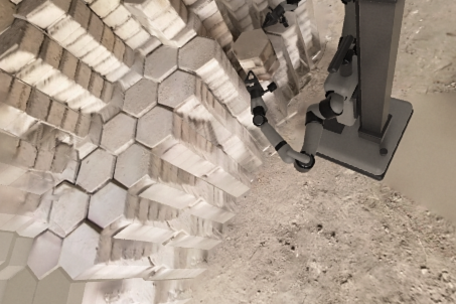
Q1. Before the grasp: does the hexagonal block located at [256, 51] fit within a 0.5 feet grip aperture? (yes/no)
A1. no

